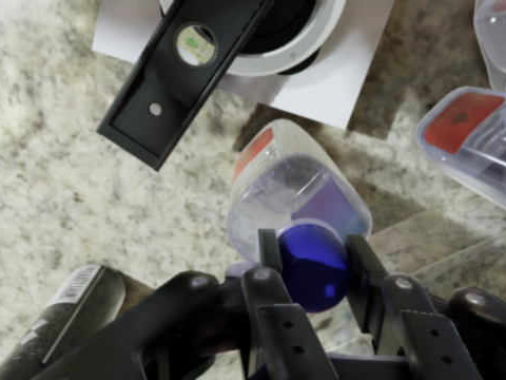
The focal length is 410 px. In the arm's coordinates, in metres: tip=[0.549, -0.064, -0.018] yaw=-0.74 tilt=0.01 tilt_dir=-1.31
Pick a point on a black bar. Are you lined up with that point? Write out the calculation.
Black bar: at (233, 22)
Spot straight below the gripper: (302, 239)
Gap right in the image ≈ -0.038 m
Gap up in the image ≈ 0.090 m
Image right, in the arm's axes = (cos(yaw), sin(yaw)) = (cos(-0.74), sin(-0.74)) = (0.738, -0.674)
Image up, in the arm's axes = (-sin(yaw), cos(yaw)) = (0.674, 0.738)
Move = gap right · image right + gap up · image up = -0.038 · (0.738, -0.674) + 0.090 · (0.674, 0.738) = (0.033, 0.092) m
New position = tip + move = (0.549, -0.064) + (0.033, 0.092) = (0.582, 0.028) m
Length of the move = √(0.033² + 0.092²) = 0.098 m
Lined up (within 0.02 m)? 0.098 ≥ 0.02, so no
